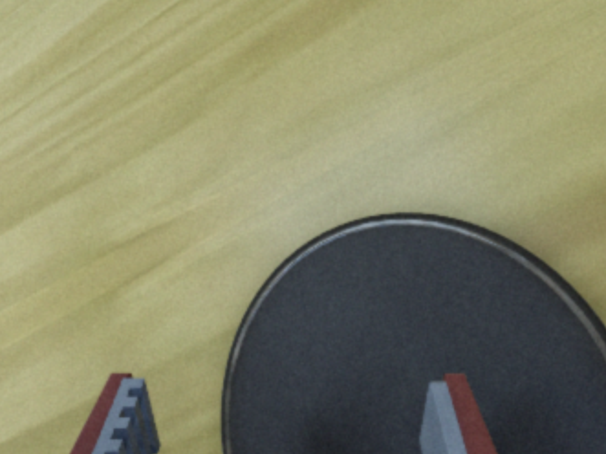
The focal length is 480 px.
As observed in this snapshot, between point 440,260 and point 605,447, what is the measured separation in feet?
0.17

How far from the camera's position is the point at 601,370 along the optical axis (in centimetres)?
11.3

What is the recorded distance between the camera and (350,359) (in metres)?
0.14

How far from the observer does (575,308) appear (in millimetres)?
117

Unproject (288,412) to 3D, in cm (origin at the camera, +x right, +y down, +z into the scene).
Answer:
(-0.4, 5.1, 14.4)

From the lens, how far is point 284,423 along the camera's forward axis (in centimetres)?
14.4

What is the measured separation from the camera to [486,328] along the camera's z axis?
125 mm

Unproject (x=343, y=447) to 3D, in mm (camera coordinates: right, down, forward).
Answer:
(11, 57, 136)

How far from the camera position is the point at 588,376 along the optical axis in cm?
11.4

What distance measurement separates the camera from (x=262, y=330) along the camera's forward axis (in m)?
0.15

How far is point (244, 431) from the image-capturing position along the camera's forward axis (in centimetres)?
14.9

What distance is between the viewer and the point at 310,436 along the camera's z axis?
14.0cm

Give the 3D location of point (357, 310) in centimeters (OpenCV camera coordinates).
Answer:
(1.6, 2.2, 13.9)
